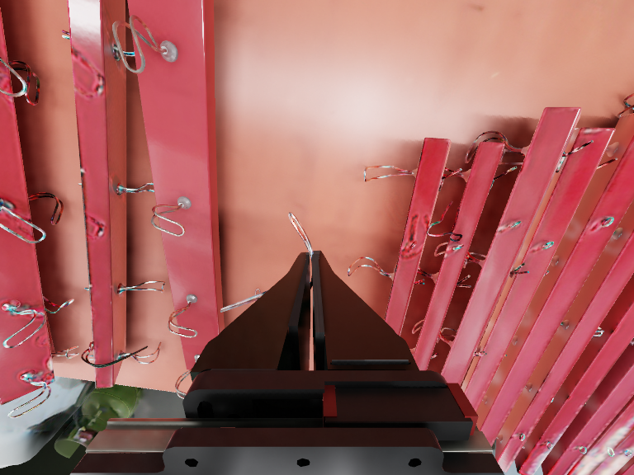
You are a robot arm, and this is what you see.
est. distance the red bar seen at (170,25) to the rail seen at (540,172): 0.232 meters.
depth order the spot at pixel (490,433) vs the rail seen at (540,172) - farther: The spot at pixel (490,433).
the red bar seen at (170,25) range from camera: 0.139 meters.
the spot at pixel (357,312) distance from lens: 0.081 meters.
the spot at pixel (4,86) depth value: 0.161 meters.
Euclidean the spot at pixel (620,258)–the spot at pixel (47,372): 0.519 meters.
